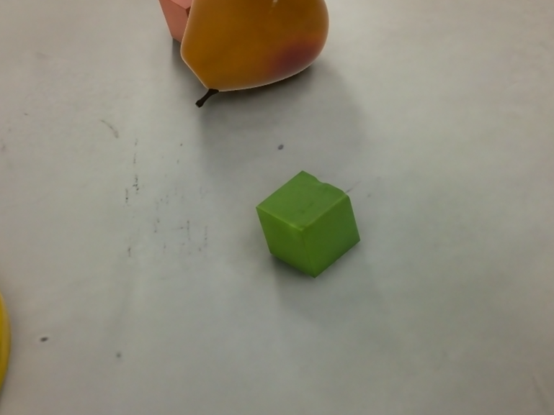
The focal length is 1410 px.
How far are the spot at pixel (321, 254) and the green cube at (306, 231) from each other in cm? 2.1
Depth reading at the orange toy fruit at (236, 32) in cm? 80.6
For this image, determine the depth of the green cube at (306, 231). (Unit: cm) 69.5
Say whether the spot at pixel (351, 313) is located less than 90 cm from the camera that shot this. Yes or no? Yes.
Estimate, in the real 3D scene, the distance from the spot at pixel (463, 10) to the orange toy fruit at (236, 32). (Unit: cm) 15.2
